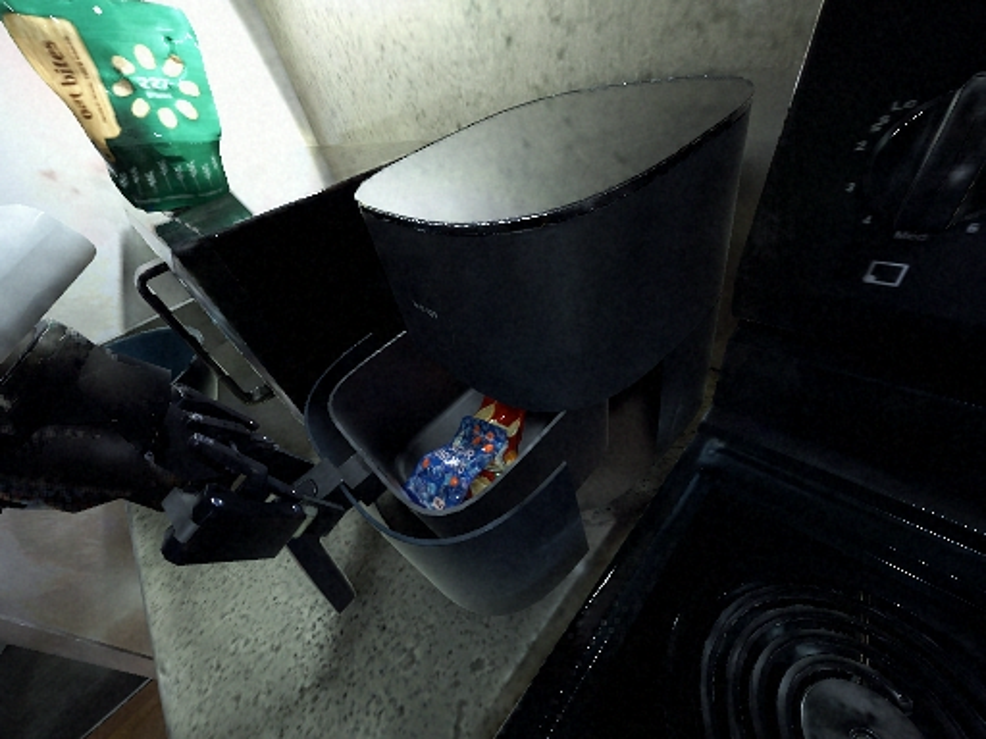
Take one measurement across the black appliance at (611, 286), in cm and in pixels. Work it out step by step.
Actual size ≈ 34.2 cm
Opposite edges: (537, 100), (674, 442)
Apparent size = sqrt((674 - 537)^2 + (442 - 100)^2) = 368 px
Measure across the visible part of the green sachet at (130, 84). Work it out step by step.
Actual size ≈ 15.3 cm
Opposite edges: (79, 121), (196, 38)
Apparent size = sqrt((196 - 79)^2 + (121 - 38)^2) = 143 px
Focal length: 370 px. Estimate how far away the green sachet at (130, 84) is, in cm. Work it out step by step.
Distance from the camera = focal length * actual size / apparent size = 370 * 15.3 / 143 = 39.6 cm
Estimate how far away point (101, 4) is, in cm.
37.2
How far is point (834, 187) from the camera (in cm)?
19.6
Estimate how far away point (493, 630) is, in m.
0.303
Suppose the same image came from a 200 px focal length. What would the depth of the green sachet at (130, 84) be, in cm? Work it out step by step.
Distance from the camera = focal length * actual size / apparent size = 200 * 15.3 / 143 = 21.4 cm
